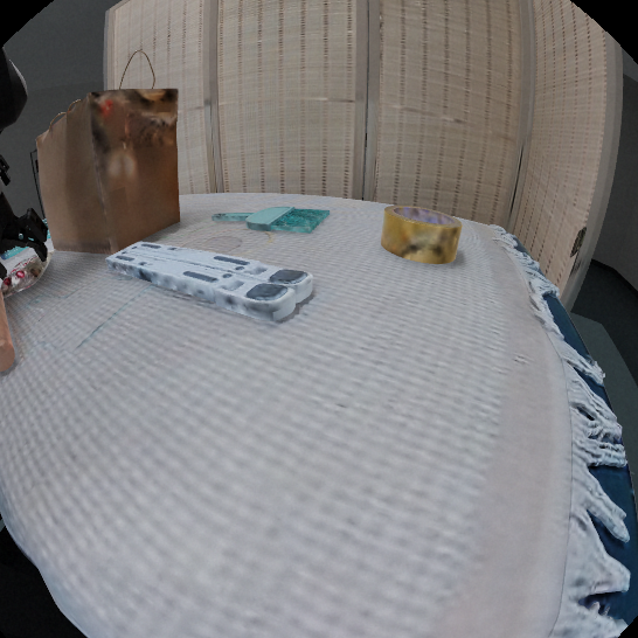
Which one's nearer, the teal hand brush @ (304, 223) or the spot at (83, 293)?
The spot at (83, 293)
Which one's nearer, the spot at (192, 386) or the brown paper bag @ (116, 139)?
The spot at (192, 386)
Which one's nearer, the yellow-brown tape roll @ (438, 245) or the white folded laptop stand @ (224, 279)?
The white folded laptop stand
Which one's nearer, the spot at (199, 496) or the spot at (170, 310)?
The spot at (199, 496)
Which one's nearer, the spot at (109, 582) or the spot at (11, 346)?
The spot at (109, 582)
